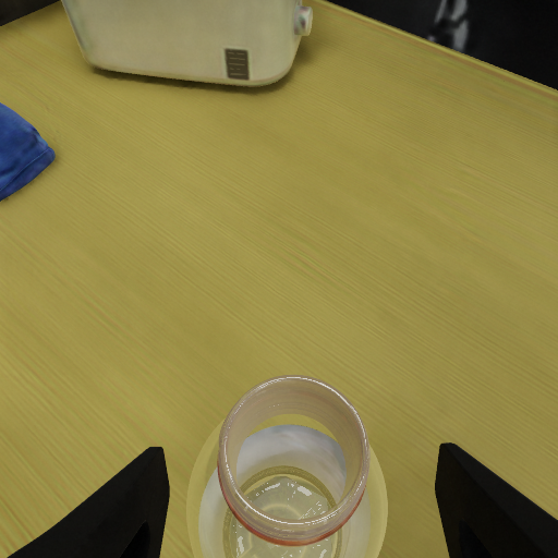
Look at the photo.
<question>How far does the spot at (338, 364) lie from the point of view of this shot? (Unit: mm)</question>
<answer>Roughly 326 mm.</answer>
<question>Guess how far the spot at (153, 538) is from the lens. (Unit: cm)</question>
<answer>Roughly 9.4 cm.</answer>
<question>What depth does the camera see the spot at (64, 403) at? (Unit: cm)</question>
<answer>Roughly 31.8 cm.</answer>
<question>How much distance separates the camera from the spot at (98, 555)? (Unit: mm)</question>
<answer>Roughly 71 mm.</answer>
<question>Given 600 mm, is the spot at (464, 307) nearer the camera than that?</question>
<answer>Yes.</answer>
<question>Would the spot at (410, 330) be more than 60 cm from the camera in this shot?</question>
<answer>No.</answer>
